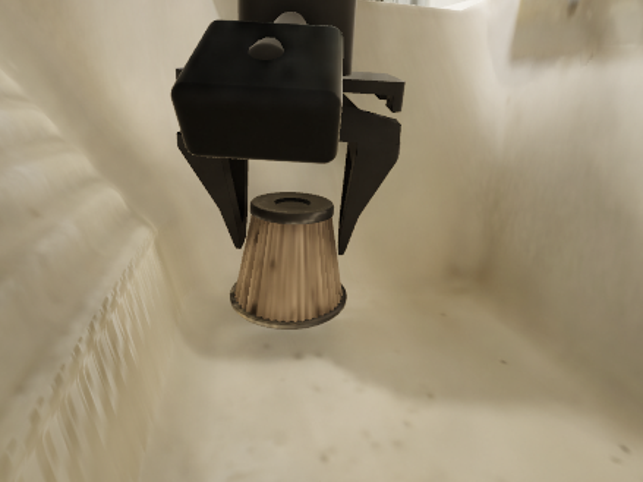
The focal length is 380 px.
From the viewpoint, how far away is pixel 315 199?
0.227 meters

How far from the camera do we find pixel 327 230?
0.699 feet

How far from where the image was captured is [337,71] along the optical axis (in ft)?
0.298

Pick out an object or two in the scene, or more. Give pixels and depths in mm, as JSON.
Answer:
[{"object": "pleated filter", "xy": [299, 223], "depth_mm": 198}]

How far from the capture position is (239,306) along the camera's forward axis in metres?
0.221

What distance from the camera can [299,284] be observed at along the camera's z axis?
0.682ft

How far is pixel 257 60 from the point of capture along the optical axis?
3.56 inches

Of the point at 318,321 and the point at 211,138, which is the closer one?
the point at 211,138

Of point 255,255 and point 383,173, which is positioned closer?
point 383,173

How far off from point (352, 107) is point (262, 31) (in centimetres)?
6.7

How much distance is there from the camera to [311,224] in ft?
0.667

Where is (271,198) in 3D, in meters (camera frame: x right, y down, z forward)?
(-0.030, -0.027, 0.225)

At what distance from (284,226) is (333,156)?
4.14 inches

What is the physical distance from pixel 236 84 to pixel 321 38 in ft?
0.106

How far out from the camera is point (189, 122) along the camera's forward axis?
3.52 inches

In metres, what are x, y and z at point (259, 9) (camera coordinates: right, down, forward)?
(-0.026, -0.099, 0.145)

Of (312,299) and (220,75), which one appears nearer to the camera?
(220,75)

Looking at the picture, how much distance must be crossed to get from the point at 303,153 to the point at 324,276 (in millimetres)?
125
